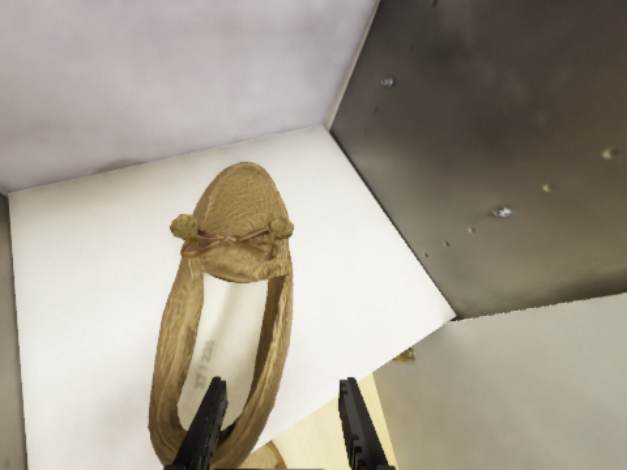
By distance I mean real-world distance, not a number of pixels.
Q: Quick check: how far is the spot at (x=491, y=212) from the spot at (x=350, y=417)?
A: ~7.8 in
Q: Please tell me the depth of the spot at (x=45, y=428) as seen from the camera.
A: ~6.2 in
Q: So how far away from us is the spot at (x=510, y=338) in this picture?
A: ~8.4 in
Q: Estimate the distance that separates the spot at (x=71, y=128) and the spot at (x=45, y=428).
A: ~9.2 in
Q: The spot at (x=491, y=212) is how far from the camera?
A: ~8.6 in
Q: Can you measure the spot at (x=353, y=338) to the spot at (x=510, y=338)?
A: ~4.8 in
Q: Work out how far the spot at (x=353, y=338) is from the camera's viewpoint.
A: ~9.6 in
